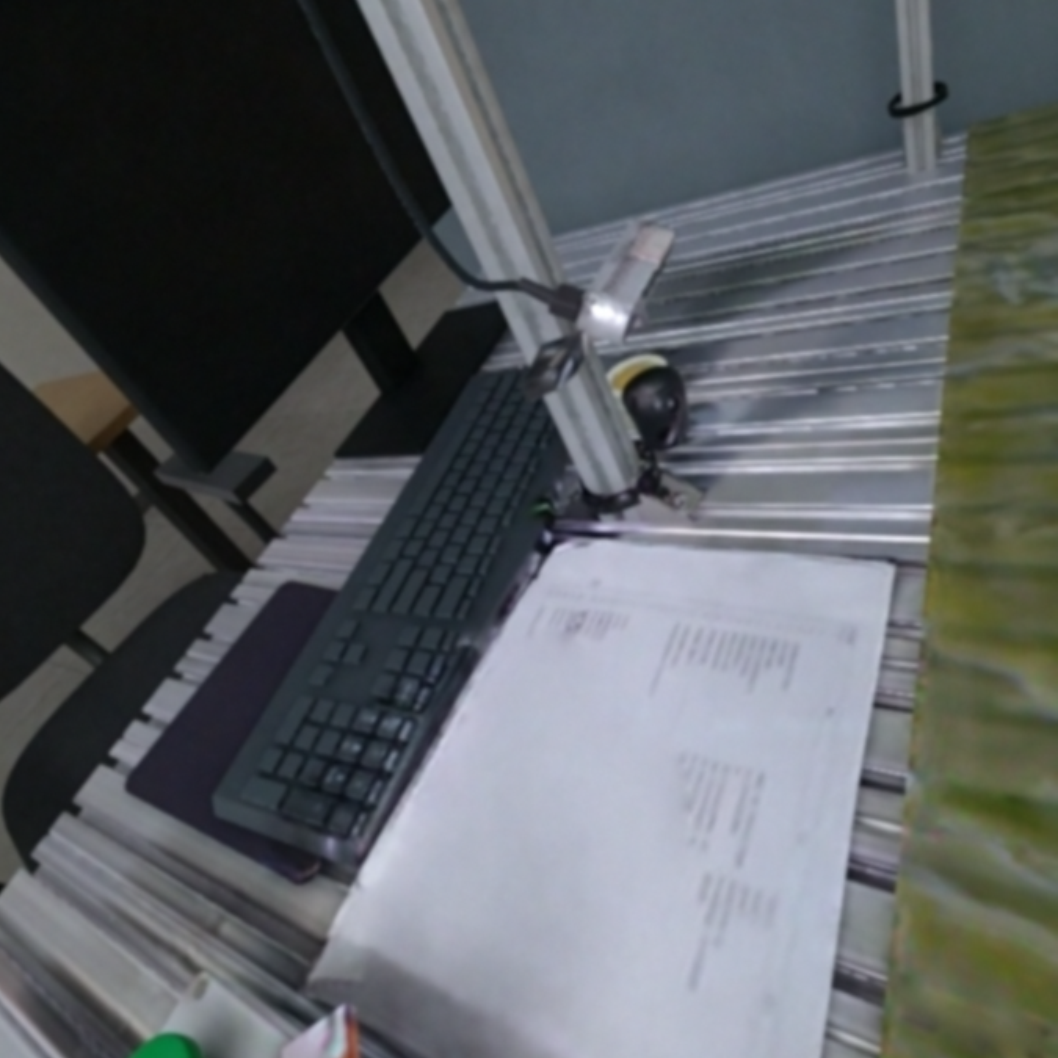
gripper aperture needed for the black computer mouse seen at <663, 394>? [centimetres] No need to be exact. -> ~4 cm
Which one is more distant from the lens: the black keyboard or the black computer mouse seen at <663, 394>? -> The black computer mouse
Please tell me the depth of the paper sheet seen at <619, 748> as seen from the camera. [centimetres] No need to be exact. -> ~36 cm
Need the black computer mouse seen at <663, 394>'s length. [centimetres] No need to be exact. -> ~6 cm
